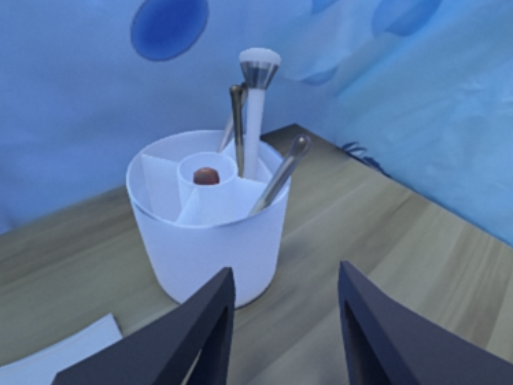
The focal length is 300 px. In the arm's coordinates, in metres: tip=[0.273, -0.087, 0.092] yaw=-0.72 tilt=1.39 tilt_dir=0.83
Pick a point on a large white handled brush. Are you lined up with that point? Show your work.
Large white handled brush: at (259, 67)
Going straight down, the gripper lands at: (268, 381)
Offset right in the image: about -0.026 m
Offset up in the image: about 0.169 m
Image right, in the arm's axes = (cos(yaw), sin(yaw)) = (cos(-0.72), sin(-0.72)) = (0.752, -0.659)
Image up, in the arm's axes = (-sin(yaw), cos(yaw)) = (0.659, 0.752)
Move = offset right * image right + offset up * image up = -0.026 * (0.752, -0.659) + 0.169 * (0.659, 0.752) = (0.092, 0.144) m
Goal = tip + move = (0.273, -0.087) + (0.092, 0.144) = (0.365, 0.057) m
Distance to move = sqrt(0.092^2 + 0.144^2) = 0.171 m
Lined up (within 0.02 m)? 0.171 >= 0.02, so no
